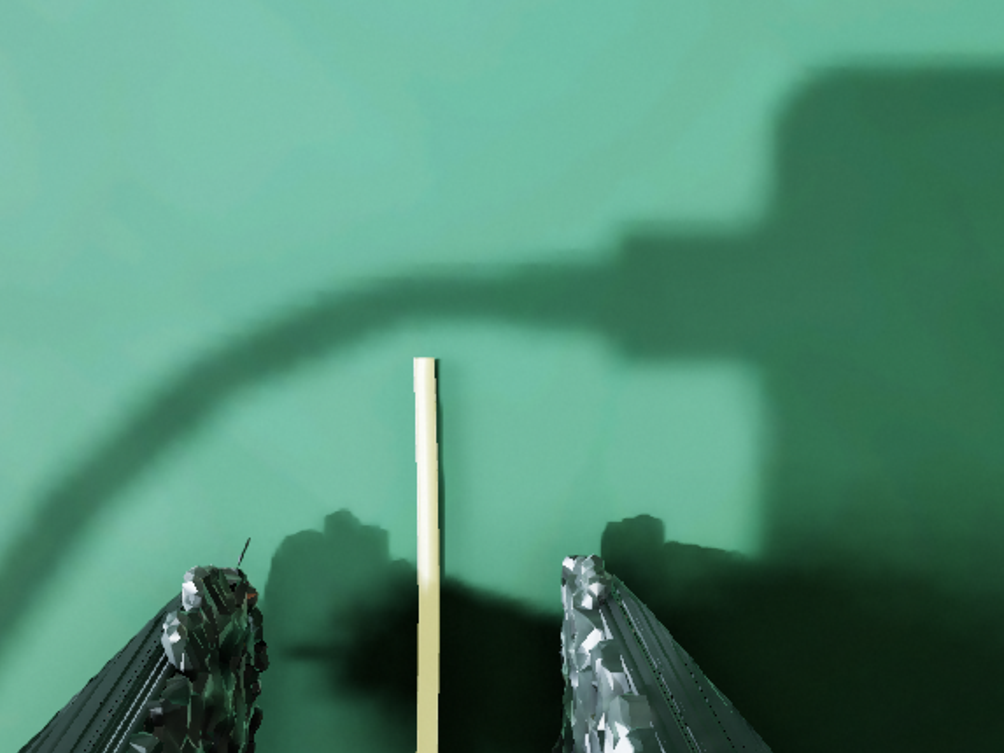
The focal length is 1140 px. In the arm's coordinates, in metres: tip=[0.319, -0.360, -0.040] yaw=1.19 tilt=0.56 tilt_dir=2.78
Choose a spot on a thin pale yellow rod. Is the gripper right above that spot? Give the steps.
Thin pale yellow rod: at (428, 466)
Going straight down, the gripper lands at: (411, 602)
Gap right in the picture ≈ 0.002 m
Gap up in the picture ≈ 0.013 m
Picture right, in the arm's axes = (cos(yaw), sin(yaw)) = (cos(1.19), sin(1.19)) = (0.372, 0.928)
Picture up, in the arm's axes = (-sin(yaw), cos(yaw)) = (-0.928, 0.372)
Move = gap right × picture right + gap up × picture up = 0.002 × (0.372, 0.928) + 0.013 × (-0.928, 0.372) = (-0.011, 0.007) m
New position = tip + move = (0.319, -0.360) + (-0.011, 0.007) = (0.308, -0.353) m
Distance to move = √((-0.011)² + 0.007²) = 0.013 m
Lined up (within 0.02 m)? 0.013 < 0.02, so yes
